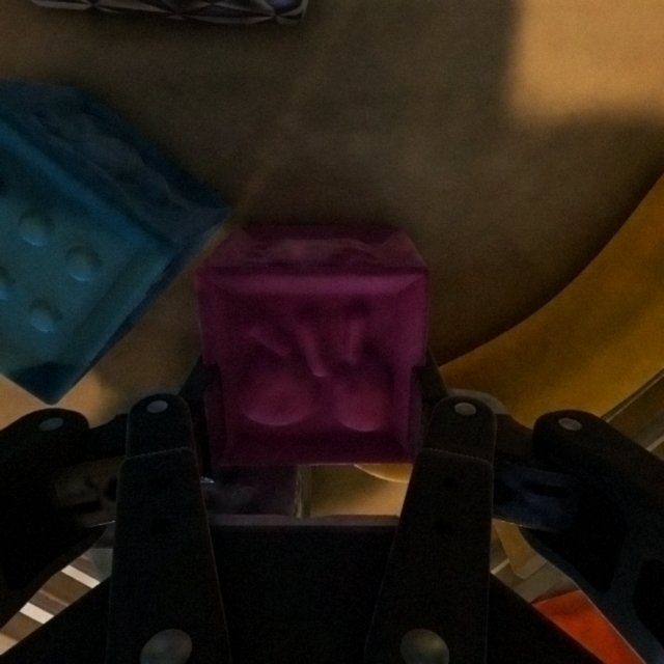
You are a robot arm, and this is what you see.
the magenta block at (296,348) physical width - 54 millimeters
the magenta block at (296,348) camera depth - 128 millimeters
